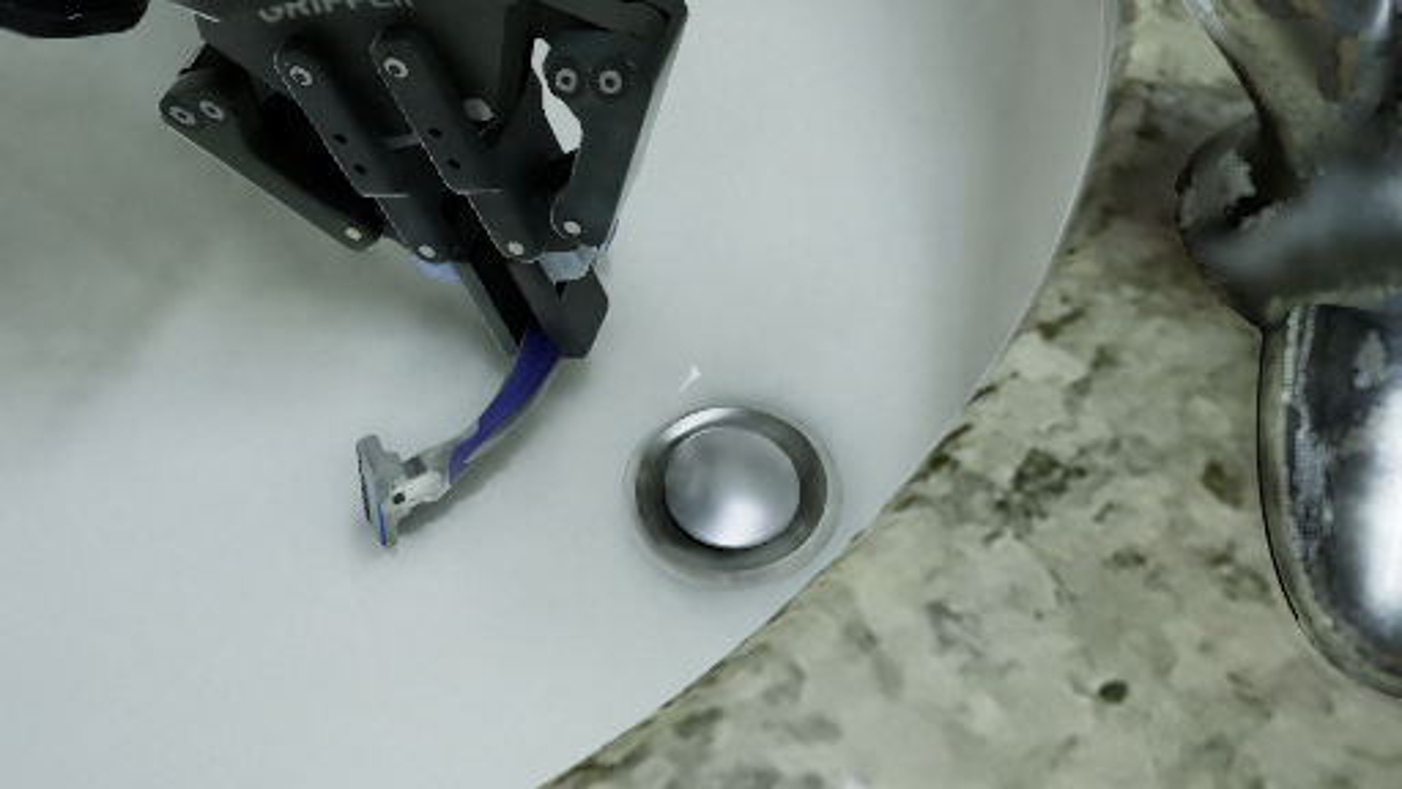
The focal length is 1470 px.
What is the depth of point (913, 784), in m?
0.192
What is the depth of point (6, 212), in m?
0.381
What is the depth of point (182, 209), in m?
0.399
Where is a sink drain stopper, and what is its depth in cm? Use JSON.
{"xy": [699, 486], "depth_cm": 38.6}
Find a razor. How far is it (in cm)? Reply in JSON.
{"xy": [436, 475], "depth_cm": 35.2}
